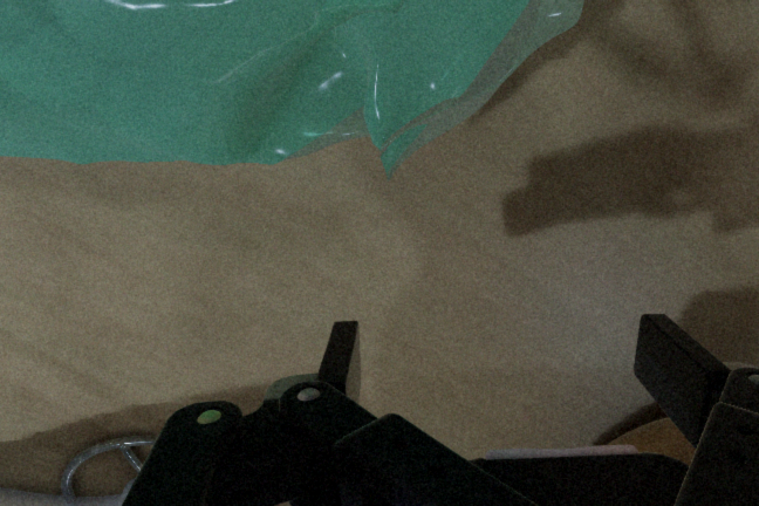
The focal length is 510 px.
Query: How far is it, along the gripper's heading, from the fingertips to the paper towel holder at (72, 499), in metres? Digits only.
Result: 0.123
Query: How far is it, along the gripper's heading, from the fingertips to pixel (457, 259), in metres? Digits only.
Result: 0.077
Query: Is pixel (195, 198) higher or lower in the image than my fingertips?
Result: higher
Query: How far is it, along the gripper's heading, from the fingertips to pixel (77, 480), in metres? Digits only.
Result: 0.125
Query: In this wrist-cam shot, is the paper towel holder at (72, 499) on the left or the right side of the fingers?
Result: left
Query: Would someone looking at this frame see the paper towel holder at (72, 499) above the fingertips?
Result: no
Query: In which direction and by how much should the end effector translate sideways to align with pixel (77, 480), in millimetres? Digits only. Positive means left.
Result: 239
